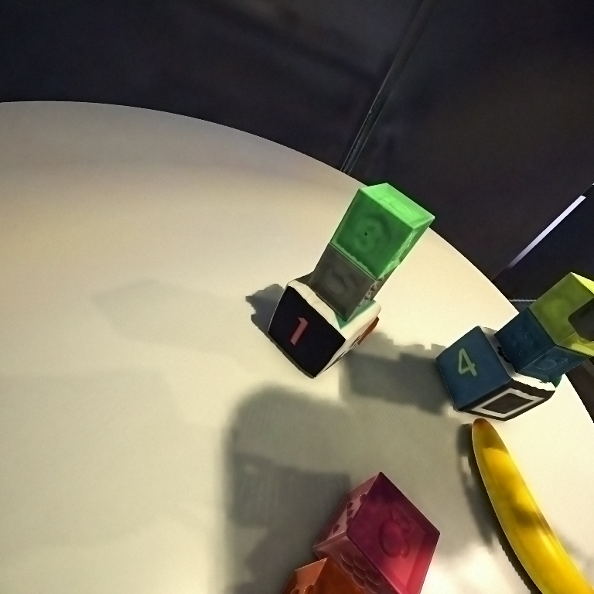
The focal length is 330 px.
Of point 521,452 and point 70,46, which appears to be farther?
point 70,46

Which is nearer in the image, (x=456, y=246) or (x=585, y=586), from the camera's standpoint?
(x=585, y=586)

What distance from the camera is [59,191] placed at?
39.5 cm

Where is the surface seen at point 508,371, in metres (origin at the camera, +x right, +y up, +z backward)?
(0.227, -0.080, -0.351)

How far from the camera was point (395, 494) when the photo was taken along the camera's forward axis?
23.4 centimetres

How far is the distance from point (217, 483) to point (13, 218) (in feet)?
1.11

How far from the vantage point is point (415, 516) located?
229 mm

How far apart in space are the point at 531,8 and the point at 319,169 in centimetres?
76.7

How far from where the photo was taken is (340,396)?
1.125 feet

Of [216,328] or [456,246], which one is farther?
[456,246]

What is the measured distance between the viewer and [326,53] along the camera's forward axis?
32.79 inches

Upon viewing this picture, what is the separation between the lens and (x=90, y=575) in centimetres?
18.6

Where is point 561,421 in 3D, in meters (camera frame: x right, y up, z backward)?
(0.373, -0.175, -0.461)

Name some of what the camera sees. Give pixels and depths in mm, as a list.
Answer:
- blue block (534, 353): 345 mm
- yellow banana (517, 506): 294 mm
- grey block (339, 281): 296 mm
- soft block (482, 394): 367 mm
- green block (379, 216): 254 mm

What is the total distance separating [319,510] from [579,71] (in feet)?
5.24

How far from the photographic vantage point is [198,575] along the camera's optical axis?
20.4 centimetres

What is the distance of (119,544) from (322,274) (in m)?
0.24

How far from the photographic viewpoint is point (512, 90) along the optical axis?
3.540 ft
